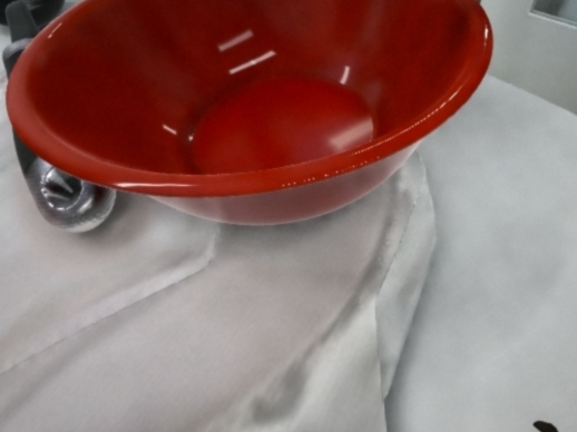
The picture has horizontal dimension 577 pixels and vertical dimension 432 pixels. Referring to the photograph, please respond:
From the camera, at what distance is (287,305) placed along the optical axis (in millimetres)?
120

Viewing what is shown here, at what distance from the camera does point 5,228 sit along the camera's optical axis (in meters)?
0.165

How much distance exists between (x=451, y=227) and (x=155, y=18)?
0.548 ft

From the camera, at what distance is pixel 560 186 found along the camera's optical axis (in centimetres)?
13.7

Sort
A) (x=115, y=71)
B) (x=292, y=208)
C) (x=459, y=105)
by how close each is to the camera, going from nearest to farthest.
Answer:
(x=459, y=105) → (x=292, y=208) → (x=115, y=71)

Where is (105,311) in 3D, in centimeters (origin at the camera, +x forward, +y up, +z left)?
(13.5, -3.2, 6.1)

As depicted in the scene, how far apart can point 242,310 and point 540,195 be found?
0.132m

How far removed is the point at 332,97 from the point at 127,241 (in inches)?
4.43

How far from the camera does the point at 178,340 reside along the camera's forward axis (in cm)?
12.1

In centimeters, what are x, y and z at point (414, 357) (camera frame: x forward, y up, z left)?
(11.3, -4.6, -4.2)

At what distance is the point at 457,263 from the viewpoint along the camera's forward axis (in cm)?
12.7

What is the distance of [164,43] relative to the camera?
0.569 feet

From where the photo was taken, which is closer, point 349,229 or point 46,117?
point 46,117

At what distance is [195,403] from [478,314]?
0.308 ft

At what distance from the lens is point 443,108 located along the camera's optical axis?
82mm

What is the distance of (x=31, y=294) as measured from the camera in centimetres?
14.4

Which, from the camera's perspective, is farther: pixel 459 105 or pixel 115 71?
pixel 115 71
